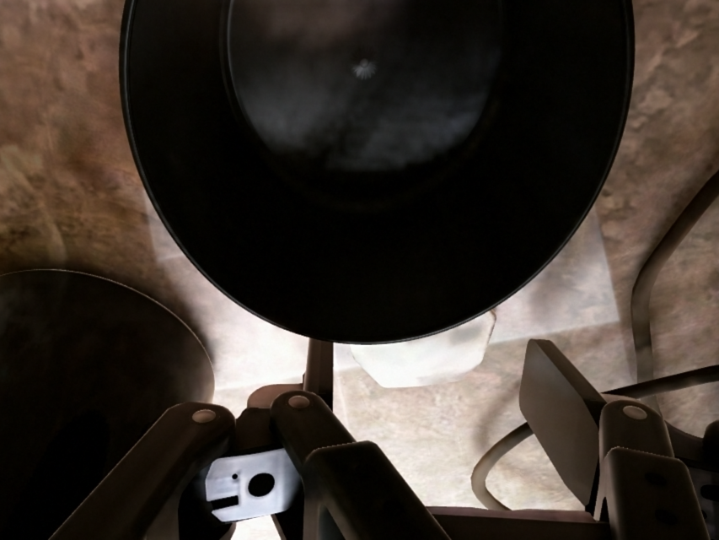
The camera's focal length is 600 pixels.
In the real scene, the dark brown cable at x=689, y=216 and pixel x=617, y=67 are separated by 7.2 cm, point to point.
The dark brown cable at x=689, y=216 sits 15.1 cm from the camera.
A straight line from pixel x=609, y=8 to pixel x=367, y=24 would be 5.0 cm long.
